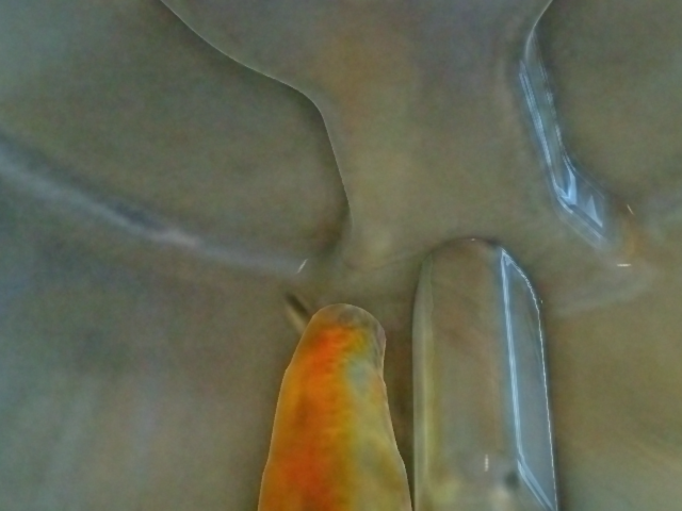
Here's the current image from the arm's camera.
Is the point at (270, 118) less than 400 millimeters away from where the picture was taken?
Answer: Yes.
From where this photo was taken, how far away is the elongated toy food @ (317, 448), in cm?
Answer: Somewhere near 13.8 centimeters.
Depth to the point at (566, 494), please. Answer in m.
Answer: Around 0.149 meters.
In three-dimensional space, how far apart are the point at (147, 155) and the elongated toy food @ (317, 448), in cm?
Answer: Straight line: 8.3 centimeters.
